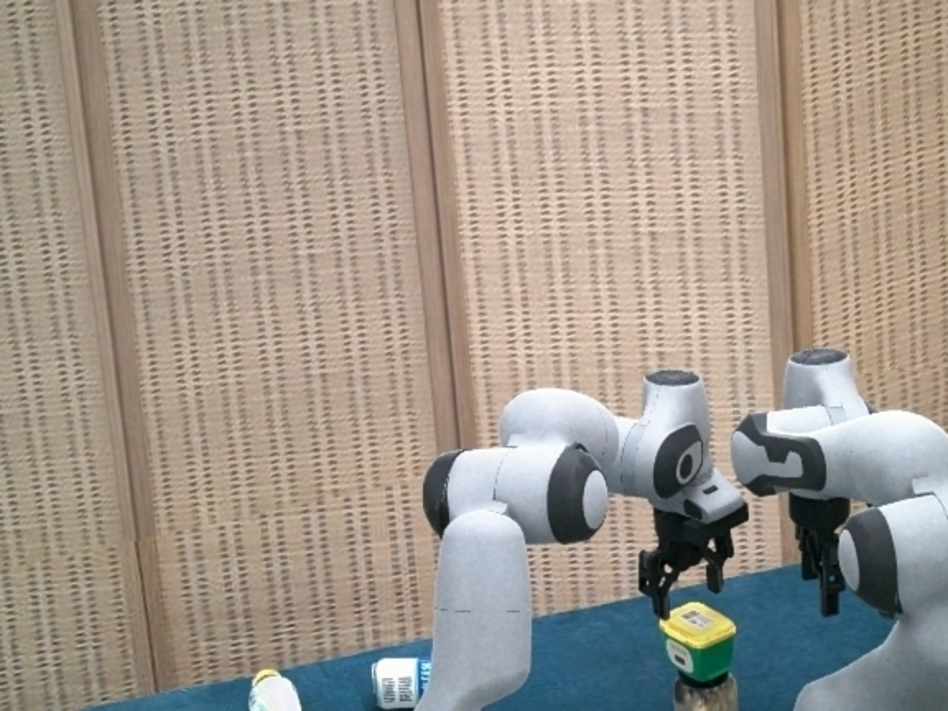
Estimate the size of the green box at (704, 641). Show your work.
Physical span: about 9.4 cm
Edge pixels: (663, 641), (733, 641)
Span in the image = 733 - 663 = 70 px
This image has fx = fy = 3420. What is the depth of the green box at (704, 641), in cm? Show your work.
Distance = focal length * physical span / span in the image = 3420 * 9.4 / 70 = 459.3 cm
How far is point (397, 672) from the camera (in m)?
4.625
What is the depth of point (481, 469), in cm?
391.0
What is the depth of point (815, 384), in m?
4.069
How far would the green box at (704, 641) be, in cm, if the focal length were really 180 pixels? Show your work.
Distance = focal length * physical span / span in the image = 180 * 9.4 / 70 = 24.2 cm
